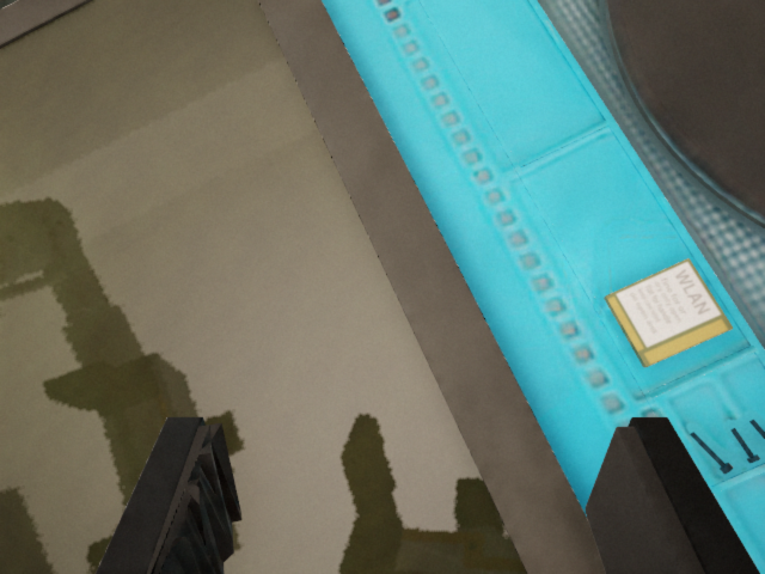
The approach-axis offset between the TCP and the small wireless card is 6.9 cm.
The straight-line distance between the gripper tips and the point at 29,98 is 23.3 cm.
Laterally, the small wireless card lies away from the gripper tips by 8.2 cm right.
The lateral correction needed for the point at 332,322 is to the left.
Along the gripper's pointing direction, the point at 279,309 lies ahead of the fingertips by 8.6 cm.
